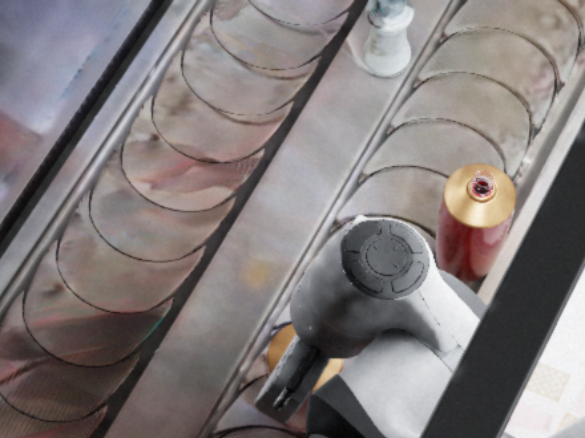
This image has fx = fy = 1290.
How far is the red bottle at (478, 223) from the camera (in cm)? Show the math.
Actual span ≈ 7.8 cm
Opposite edges: (438, 214), (507, 231)
Span in pixels = sqrt((507 - 438)^2 + (231 - 214)^2) = 71 px
Depth = focal length * actual span / span in pixels = 1290 * 7.8 / 71 = 141.7 cm
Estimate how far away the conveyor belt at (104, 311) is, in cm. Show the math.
Actual span ≈ 16.4 cm
Opposite edges: (36, 270), (147, 338)
Span in pixels = sqrt((147 - 36)^2 + (338 - 270)^2) = 130 px
Depth = focal length * actual span / span in pixels = 1290 * 16.4 / 130 = 162.7 cm
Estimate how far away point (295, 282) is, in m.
1.56
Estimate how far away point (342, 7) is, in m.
1.69
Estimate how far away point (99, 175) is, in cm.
162.3
